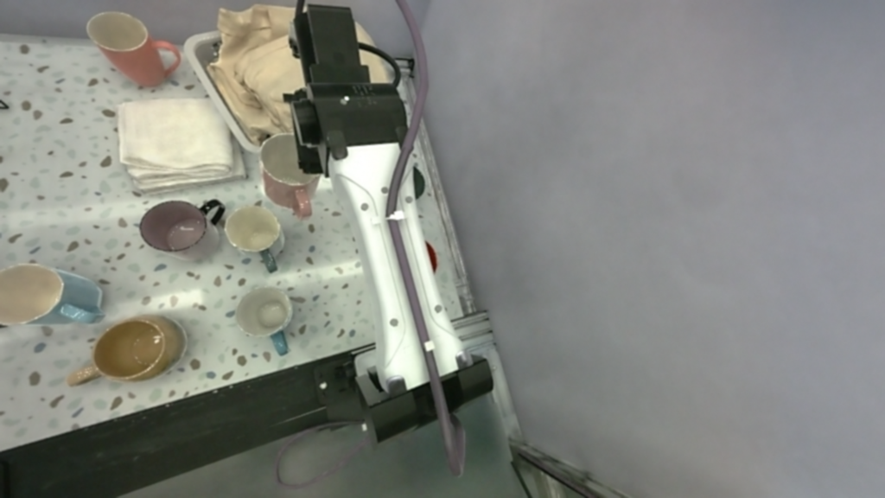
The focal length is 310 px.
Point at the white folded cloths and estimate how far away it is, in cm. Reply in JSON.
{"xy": [170, 136], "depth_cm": 59.8}
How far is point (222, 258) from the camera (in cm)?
60.5
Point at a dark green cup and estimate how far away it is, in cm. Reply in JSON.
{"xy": [245, 223], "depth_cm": 58.2}
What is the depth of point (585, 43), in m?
0.410
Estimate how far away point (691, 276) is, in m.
0.348
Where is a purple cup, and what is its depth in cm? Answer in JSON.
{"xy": [178, 229], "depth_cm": 58.7}
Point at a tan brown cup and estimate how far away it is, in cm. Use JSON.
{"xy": [127, 361], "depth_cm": 50.8}
